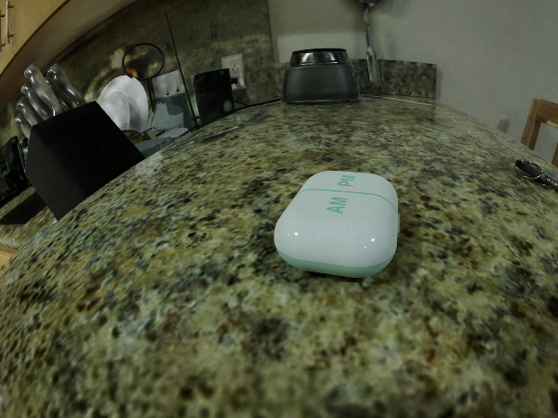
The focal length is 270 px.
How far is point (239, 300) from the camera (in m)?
0.09
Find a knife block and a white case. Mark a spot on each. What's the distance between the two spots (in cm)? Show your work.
Knife block: pixel (55, 167), depth ~ 22.9 cm
White case: pixel (345, 205), depth ~ 9.2 cm
Offset across the image ~ 33.2 cm
Depth offset = 22.9 - 9.2 = 13.7 cm
Straight-line distance = sqrt(offset across the image**2 + depth offset**2) = sqrt(33.2**2 + 13.7**2) = 35.9 cm
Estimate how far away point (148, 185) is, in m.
0.20
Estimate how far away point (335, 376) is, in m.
0.07
